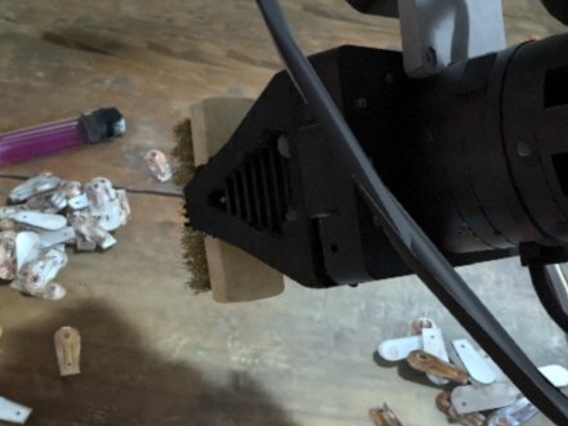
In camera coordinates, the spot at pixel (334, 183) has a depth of 26.5 centimeters.
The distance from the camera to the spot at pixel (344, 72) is 26.3 centimeters.
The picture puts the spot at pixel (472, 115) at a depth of 26.2 centimeters.
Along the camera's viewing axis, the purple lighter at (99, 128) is 54.7 centimeters out.
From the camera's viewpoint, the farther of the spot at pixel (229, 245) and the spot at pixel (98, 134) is the spot at pixel (98, 134).
